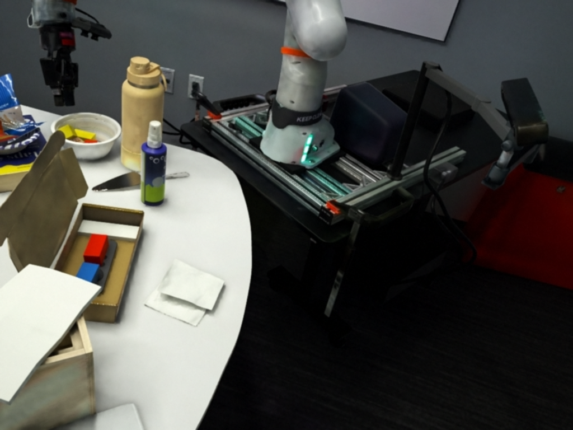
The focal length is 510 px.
Prompt: Taking depth into account, what's the distance between the white napkin @ column 182, row 302 and the cake server @ column 123, row 178? Report lengths in cm. Digits only.
Response: 38.8

Prompt: Between the white napkin @ column 182, row 302 and the cake server @ column 123, row 178, what's closest to the camera?
Response: white napkin

Prompt: From the camera, how far is the cardboard box @ column 37, row 239? Report lengths in cm. Digits only.
Response: 84.0

